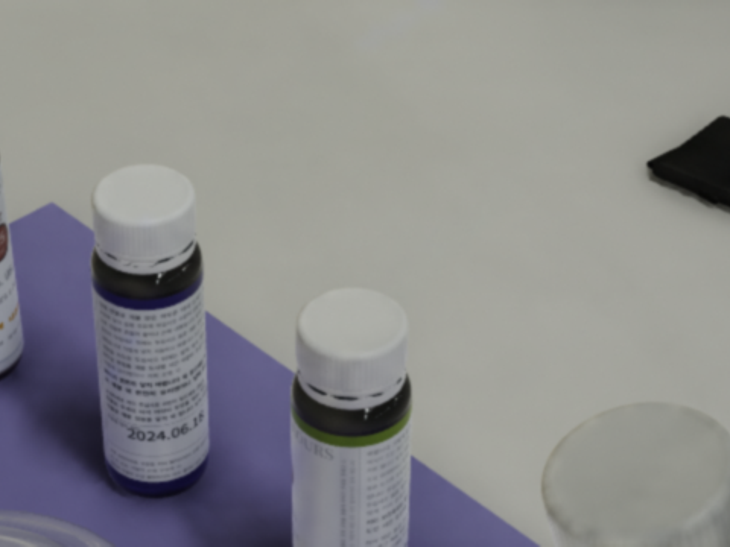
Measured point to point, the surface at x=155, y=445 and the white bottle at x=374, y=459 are 71 millimeters apart.
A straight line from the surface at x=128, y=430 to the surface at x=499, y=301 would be 118 millimeters long.
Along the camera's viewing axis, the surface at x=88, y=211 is 533 millimeters out.
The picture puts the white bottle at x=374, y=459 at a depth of 377 millimeters.
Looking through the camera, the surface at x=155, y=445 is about 430 millimeters away.
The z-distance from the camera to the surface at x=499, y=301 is 504 millimeters.
